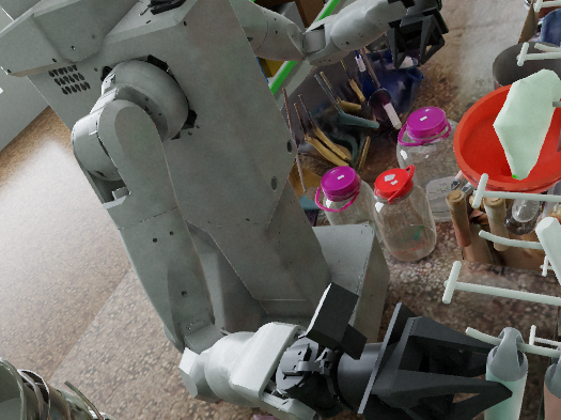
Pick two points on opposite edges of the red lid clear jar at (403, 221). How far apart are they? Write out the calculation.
Physical span ≈ 17.4 cm
Endpoints: (378, 229), (432, 213)
Apparent span = √((432 - 378)² + (229 - 213)²) = 56 px
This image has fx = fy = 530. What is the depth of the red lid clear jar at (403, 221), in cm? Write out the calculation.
Distance from the camera = focal length · physical span / apparent span = 530 · 17.4 / 56 = 164.7 cm
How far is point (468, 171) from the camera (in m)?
0.506
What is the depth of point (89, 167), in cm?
87.6
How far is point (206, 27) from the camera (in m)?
0.907
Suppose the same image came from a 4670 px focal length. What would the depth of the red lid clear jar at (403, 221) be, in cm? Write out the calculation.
Distance from the camera = focal length · physical span / apparent span = 4670 · 17.4 / 56 = 1451.0 cm
